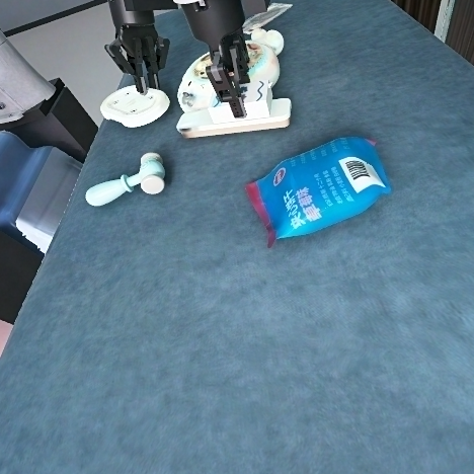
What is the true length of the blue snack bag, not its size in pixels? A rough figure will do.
16 cm
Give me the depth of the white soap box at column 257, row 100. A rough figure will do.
46 cm
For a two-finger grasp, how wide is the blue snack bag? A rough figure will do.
9 cm
